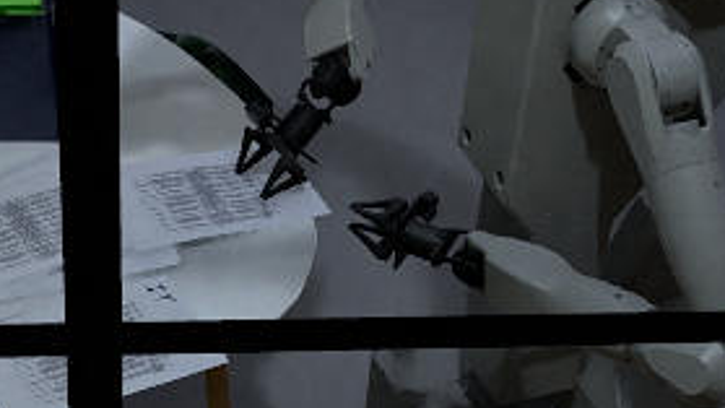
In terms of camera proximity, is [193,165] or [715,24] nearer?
[715,24]

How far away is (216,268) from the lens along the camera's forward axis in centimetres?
264.2

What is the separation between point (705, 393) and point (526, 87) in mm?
526

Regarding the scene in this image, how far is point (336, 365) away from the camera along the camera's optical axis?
3564 millimetres

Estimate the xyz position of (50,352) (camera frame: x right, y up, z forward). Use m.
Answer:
(-0.343, -0.163, 1.900)

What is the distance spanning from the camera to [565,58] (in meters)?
2.567

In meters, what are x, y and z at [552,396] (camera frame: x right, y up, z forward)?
(0.342, -0.346, 3.088)

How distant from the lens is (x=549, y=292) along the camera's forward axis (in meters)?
2.577

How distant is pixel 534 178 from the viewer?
105.76 inches

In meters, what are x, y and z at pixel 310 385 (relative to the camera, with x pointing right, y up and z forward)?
(-0.106, -0.371, 3.508)

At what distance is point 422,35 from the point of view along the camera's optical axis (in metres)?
4.616

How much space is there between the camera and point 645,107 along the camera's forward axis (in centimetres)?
241.9

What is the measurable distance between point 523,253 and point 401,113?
1708 millimetres

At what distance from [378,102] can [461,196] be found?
1.364 feet

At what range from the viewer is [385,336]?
196.5 centimetres

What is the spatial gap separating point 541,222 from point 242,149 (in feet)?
1.637

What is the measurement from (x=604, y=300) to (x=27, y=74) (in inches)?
38.98

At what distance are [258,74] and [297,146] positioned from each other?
5.504 feet

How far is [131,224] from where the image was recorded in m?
2.690
